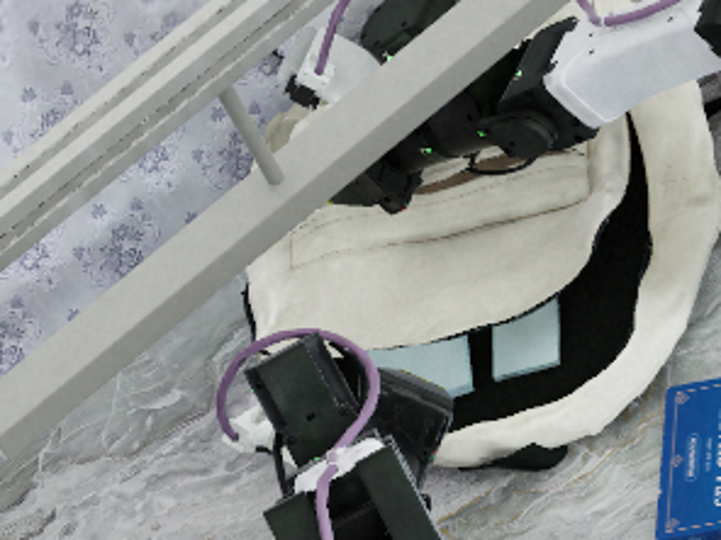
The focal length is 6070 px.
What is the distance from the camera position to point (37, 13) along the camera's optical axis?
4.376m

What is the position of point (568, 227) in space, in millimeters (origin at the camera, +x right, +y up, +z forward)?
(147, 30, 4284)

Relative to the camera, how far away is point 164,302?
10.429ft

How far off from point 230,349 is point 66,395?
4.218ft

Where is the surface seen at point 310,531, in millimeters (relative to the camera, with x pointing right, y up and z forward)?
(-30, -158, 3667)

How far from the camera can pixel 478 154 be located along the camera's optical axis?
4.260 m

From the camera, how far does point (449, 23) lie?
323.6 cm

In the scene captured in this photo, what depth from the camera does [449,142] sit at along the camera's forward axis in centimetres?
422.3

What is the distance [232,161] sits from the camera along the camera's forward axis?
4.540m

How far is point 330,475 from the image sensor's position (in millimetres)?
3704

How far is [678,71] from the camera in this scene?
13.310 feet

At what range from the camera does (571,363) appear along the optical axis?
430.4 centimetres

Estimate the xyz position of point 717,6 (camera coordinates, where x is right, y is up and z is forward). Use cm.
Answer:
(23.3, 17.2, 396.7)
